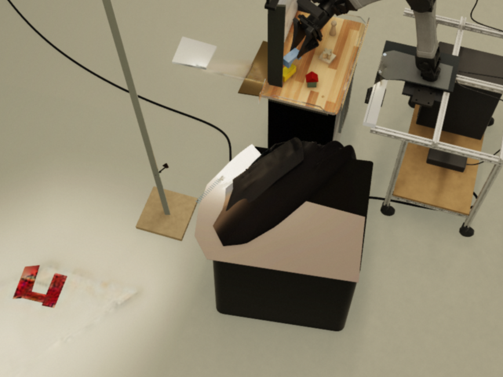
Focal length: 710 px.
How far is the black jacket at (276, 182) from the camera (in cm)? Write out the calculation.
True size ≈ 43.2 cm
Edge pixels: (217, 233), (321, 145)
Size in the image = √((321 − 217)² + (233 − 145)²) = 136 px
Distance = focal length × true size / size in the image = 710 × 43.2 / 136 = 225.5 cm
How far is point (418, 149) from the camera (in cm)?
264.4
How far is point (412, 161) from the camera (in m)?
2.62
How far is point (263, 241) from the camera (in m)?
2.09
